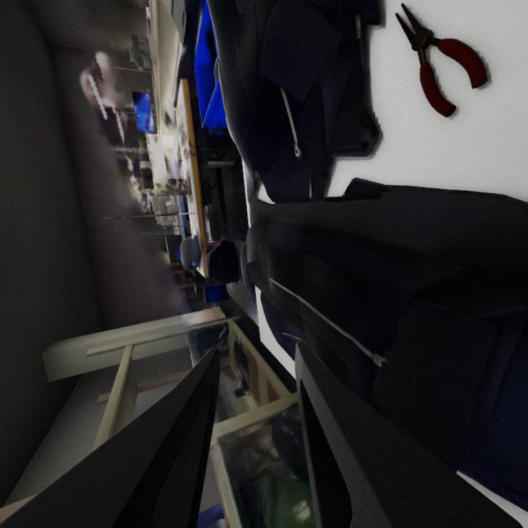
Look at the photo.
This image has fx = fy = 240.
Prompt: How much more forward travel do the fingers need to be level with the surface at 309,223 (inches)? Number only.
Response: 12.0

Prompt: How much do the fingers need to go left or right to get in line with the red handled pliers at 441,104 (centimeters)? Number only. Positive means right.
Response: +15.2

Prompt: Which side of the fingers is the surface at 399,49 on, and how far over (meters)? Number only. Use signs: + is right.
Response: +0.137

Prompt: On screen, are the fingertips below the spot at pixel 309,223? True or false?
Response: true

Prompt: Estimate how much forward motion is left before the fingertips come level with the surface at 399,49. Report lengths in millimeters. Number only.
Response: 213

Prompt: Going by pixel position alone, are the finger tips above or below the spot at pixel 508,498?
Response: above

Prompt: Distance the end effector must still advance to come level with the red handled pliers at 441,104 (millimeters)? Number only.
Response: 150

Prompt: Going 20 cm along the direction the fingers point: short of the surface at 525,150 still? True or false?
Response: false

